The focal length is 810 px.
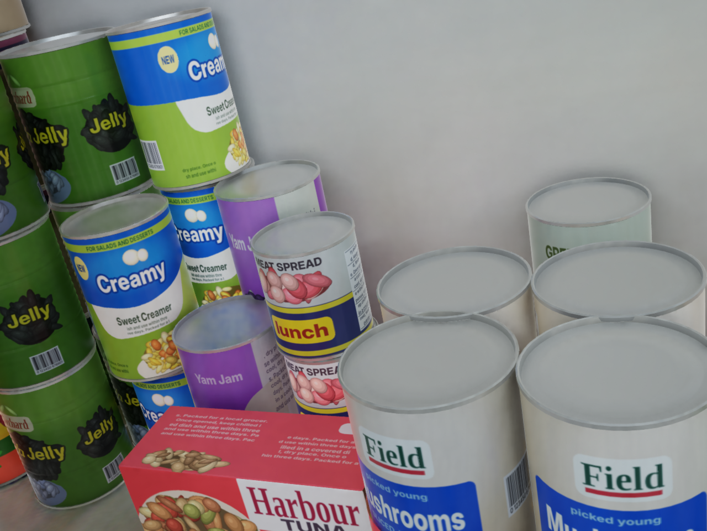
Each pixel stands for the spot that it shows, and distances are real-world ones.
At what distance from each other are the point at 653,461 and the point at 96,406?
0.466 metres

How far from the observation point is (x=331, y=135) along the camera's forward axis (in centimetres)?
59.9

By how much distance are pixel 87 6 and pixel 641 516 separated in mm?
544

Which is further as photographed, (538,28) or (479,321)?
(538,28)

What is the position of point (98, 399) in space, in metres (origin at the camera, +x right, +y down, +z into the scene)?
(-0.199, 0.104, 0.631)

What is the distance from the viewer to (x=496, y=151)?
1.826ft

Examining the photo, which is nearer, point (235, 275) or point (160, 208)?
point (160, 208)

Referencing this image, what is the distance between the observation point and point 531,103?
53.2 centimetres

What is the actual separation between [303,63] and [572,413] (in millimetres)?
373

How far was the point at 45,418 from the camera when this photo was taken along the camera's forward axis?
0.605m

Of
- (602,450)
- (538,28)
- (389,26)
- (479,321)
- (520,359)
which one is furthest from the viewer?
(389,26)

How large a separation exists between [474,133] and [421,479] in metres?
0.303

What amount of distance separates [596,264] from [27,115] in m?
0.409

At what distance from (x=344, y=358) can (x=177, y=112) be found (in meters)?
0.276

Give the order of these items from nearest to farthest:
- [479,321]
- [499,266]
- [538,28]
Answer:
[479,321], [499,266], [538,28]

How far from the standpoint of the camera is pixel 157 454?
0.475 m

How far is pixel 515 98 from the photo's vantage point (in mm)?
535

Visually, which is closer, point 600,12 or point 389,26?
point 600,12

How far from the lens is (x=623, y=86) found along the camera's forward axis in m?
0.506

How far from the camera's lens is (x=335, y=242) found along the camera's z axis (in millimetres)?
465

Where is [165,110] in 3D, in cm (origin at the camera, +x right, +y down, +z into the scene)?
(-12.7, -10.5, 55.0)

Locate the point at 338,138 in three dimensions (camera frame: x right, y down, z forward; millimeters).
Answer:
(-11, -94, 598)

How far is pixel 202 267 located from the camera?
608 mm
